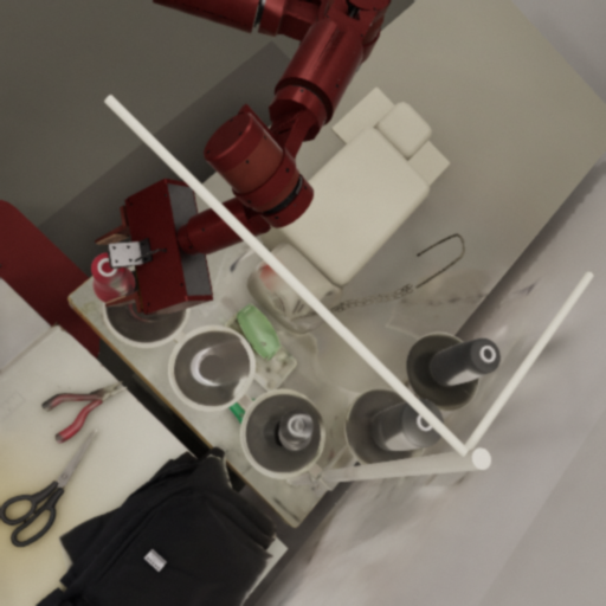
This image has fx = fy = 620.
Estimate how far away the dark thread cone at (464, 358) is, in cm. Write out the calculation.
Actual size ≈ 5.6 cm
Edge pixels: (459, 343), (472, 381)
Apparent size = √((472 − 459)² + (381 − 343)²) = 40 px
Distance = focal length × actual size / apparent size = 620 × 5.6 / 40 = 86.8 cm
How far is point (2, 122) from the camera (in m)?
1.792
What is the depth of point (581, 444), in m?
0.682
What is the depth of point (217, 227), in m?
0.647
